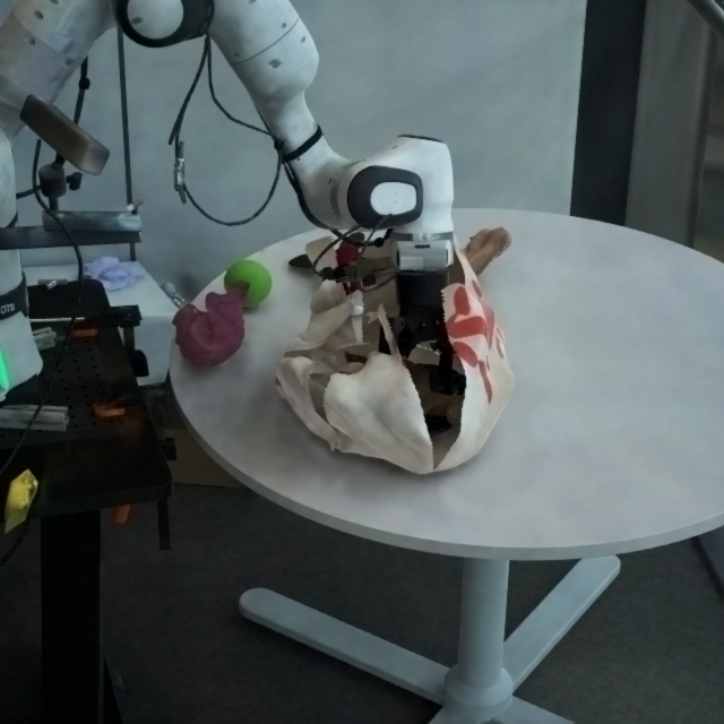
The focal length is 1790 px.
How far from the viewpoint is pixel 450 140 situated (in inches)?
154.90

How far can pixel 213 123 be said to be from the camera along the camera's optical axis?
3.825 metres

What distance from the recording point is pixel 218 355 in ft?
8.769

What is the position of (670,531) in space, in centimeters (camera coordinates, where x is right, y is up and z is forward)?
(40.8, -22.4, 237.5)

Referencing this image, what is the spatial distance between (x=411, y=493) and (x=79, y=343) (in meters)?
0.580

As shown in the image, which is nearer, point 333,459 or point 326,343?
point 333,459

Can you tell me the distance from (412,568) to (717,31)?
120.7 centimetres

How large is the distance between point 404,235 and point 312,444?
0.326 m

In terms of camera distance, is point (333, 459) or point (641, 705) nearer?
point (333, 459)

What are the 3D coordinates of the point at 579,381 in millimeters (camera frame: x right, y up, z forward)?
(328, -30, 2697)

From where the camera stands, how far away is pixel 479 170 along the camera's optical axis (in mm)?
3982

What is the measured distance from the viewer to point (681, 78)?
3951 millimetres

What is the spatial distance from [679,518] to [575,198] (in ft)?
5.764

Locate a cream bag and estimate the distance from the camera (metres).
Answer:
(370, 411), 2.376 metres

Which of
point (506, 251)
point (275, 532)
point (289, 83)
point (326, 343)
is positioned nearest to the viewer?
point (289, 83)

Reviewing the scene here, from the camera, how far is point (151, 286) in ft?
12.603

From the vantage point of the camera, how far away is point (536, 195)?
4.037 meters

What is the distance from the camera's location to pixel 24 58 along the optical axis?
226.5 cm
